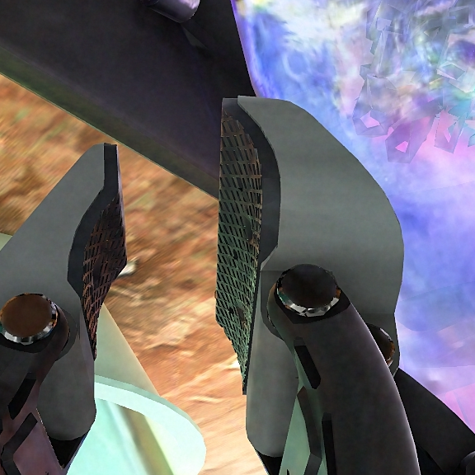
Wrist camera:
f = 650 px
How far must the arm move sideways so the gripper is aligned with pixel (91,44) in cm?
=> Something like 2.2 centimeters to the left.
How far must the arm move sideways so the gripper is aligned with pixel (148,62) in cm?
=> Something like 0.7 centimeters to the left.
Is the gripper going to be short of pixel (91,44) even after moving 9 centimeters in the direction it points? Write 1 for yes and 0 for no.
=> 0
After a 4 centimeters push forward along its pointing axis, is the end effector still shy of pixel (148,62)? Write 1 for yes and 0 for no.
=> 1
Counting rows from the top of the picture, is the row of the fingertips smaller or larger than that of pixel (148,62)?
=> The row number is larger for the fingertips.
